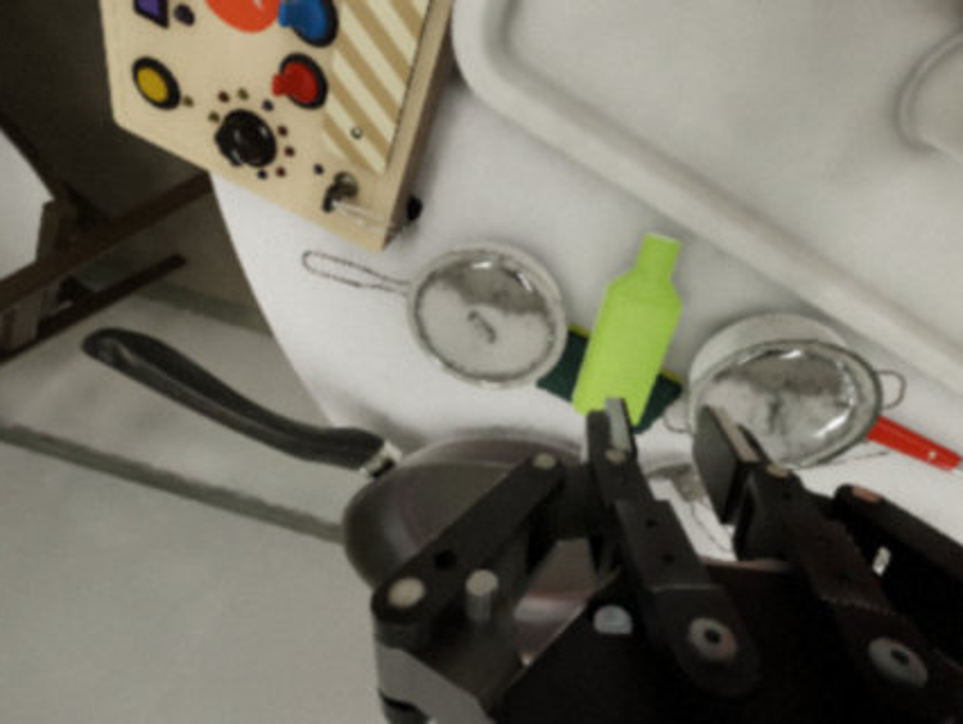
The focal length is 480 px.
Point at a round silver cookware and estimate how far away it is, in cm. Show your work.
Position in the image: (478, 302)
Endpoints: (416, 284), (555, 354)
Apparent span = √((555 - 416)² + (354 - 284)²) = 156 px
Physical span ≈ 9.3 cm
Distance = focal length · physical span / apparent span = 480 · 9.3 / 156 = 28.6 cm
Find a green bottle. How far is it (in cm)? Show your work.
Position in the image: (629, 356)
Endpoints: (590, 335), (662, 357)
Apparent span = √((662 - 590)² + (357 - 335)²) = 75 px
Physical span ≈ 4.2 cm
Distance = focal length · physical span / apparent span = 480 · 4.2 / 75 = 26.9 cm
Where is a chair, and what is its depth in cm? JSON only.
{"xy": [23, 207], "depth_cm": 73.9}
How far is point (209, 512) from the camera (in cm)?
89.2
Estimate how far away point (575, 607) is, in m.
0.514
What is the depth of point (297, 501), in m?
0.956
